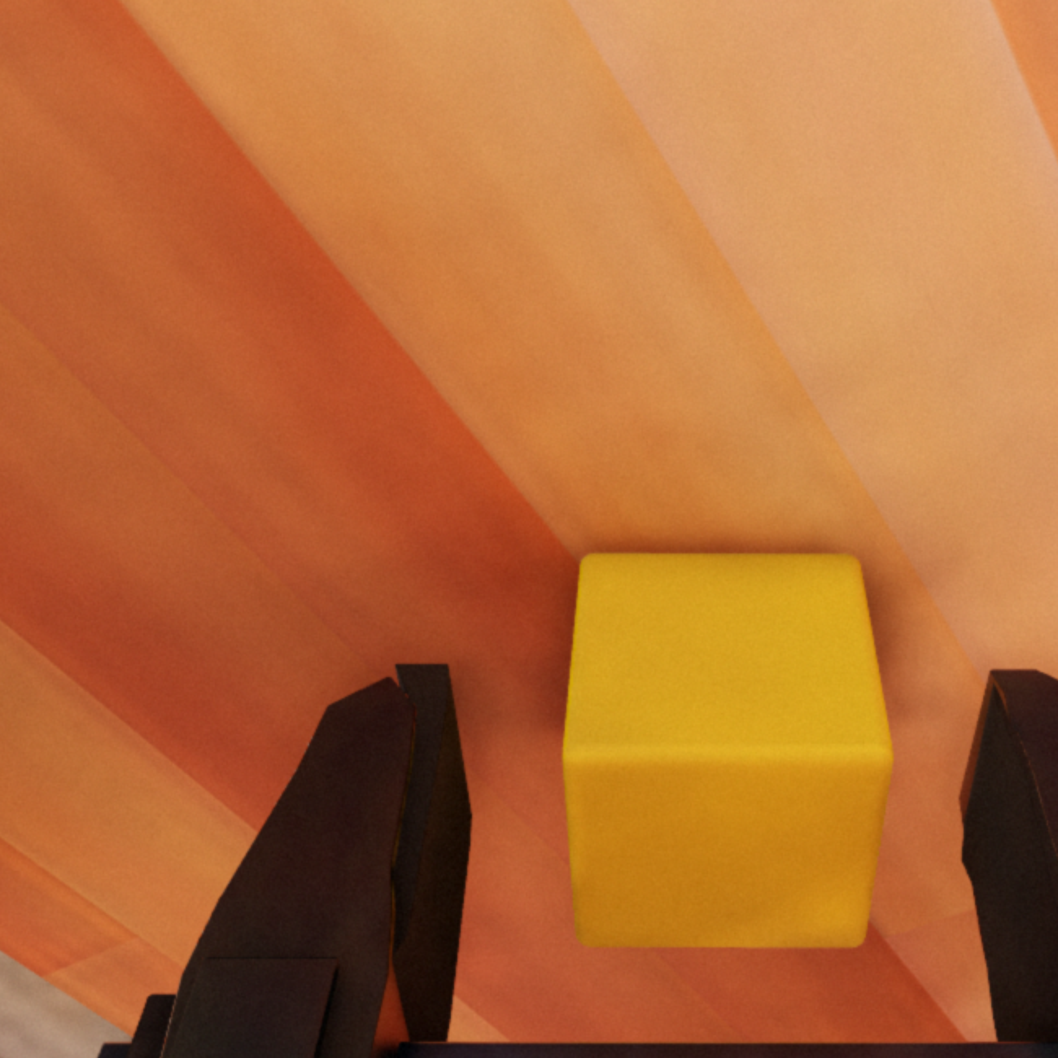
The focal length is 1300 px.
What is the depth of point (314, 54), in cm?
10.6
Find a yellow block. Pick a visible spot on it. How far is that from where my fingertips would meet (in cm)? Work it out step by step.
Where the fingertips would meet: pixel (711, 738), depth ≈ 13.8 cm
Yellow block: pixel (677, 834), depth ≈ 12.1 cm
Forward = object depth - fingertip depth = 12.1 - 13.8 = -1.7 cm
Right of the fingertips ≈ -0.4 cm
Down from the fingertips ≈ 0.6 cm
Distance = sqrt(forward^2 + right^2 + down^2) = sqrt((-1.7)^2 + (-0.4)^2 + 0.6^2) = 1.8 cm
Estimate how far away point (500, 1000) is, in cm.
19.0
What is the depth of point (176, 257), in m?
0.117
